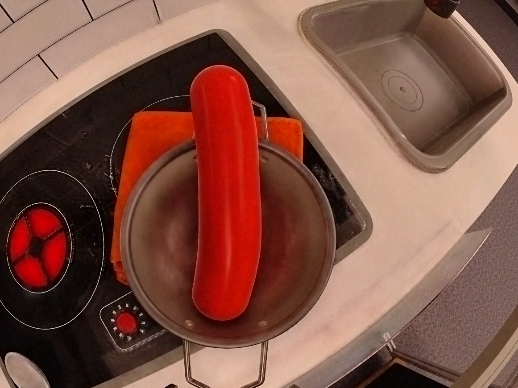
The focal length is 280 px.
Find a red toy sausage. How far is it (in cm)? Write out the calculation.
Location: (220, 244)
Endpoints: (198, 193), (260, 192)
Span in the image = √((260 - 198)² + (193 - 192)²) = 62 px
Physical span ≈ 2.5 cm
Depth = focal length · physical span / span in the image = 280 · 2.5 / 62 = 11.3 cm
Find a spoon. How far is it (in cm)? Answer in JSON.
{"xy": [29, 375], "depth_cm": 13.0}
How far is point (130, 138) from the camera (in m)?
0.162
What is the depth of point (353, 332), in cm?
14.9
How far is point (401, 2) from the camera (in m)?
0.218
